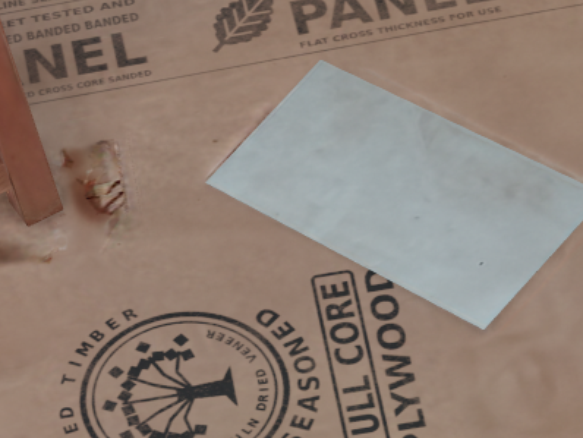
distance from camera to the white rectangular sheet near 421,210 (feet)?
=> approximately 11.8 ft
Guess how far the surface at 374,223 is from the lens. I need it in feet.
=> approximately 11.8 ft
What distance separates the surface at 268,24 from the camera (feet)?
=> approximately 12.4 ft
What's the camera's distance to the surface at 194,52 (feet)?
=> approximately 12.3 ft
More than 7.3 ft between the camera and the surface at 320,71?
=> yes
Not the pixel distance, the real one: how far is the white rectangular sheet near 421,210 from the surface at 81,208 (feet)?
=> approximately 1.1 ft
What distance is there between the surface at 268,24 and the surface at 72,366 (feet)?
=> approximately 1.5 ft
